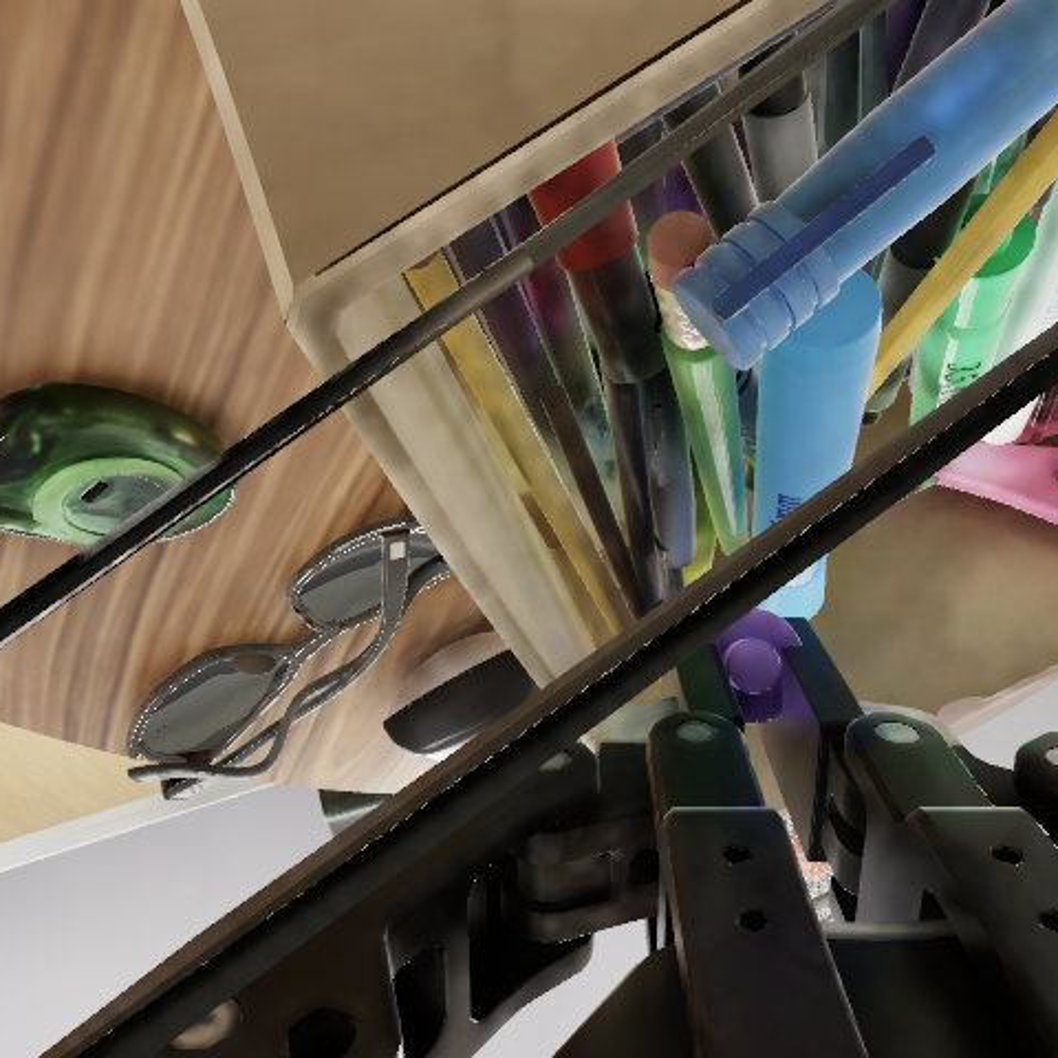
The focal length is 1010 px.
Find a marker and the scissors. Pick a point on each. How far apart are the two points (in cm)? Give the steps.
Marker: at (818, 236), depth ~ 10.7 cm
Scissors: at (1037, 468), depth ~ 27.1 cm
Difference across the image ~ 10.3 cm
Depth difference = 27.1 - 10.7 = 16.4 cm
Distance = sqrt(difference across the image**2 + depth difference**2) = sqrt(10.3**2 + 16.4**2) = 19.4 cm
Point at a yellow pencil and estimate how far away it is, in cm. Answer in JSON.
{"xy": [946, 276], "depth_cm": 18.7}
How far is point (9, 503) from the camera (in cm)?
21.1
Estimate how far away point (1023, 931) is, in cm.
8.3
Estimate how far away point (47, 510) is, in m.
0.215
